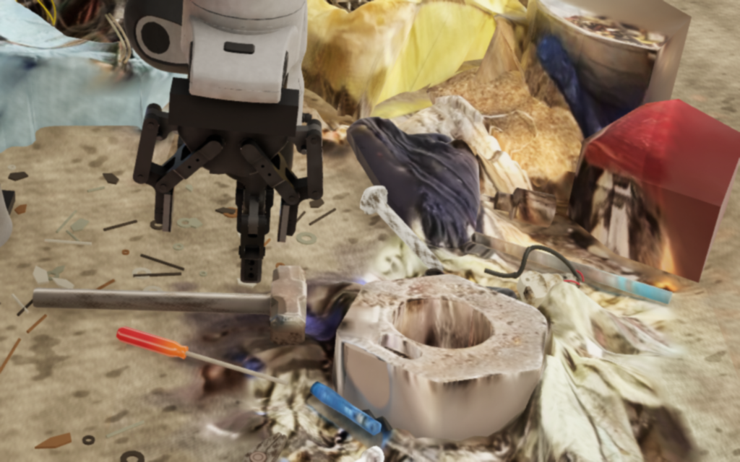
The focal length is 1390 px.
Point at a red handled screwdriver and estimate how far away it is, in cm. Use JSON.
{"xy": [155, 342], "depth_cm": 146.1}
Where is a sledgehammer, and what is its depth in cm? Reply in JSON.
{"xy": [293, 312], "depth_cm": 147.8}
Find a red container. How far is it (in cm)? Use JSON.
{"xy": [629, 169], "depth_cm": 169.3}
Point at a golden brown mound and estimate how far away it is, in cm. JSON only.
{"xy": [530, 128], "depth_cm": 189.7}
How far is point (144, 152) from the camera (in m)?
1.068
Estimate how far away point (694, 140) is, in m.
1.760
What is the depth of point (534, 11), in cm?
190.8
